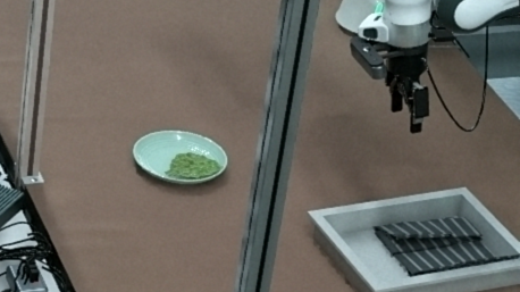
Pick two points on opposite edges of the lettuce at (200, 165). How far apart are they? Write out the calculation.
Real size ≈ 11.1 cm
Endpoints: (171, 163), (223, 167)
Apparent size = √((223 − 171)² + (167 − 163)²) = 52 px
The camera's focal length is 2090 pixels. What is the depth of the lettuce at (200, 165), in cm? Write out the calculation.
Distance = focal length × real size / apparent size = 2090 × 11.1 / 52 = 446.1 cm
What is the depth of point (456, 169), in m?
4.50
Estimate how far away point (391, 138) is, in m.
4.59
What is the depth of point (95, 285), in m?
3.99
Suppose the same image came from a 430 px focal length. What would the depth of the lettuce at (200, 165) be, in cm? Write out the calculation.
Distance = focal length × real size / apparent size = 430 × 11.1 / 52 = 91.8 cm
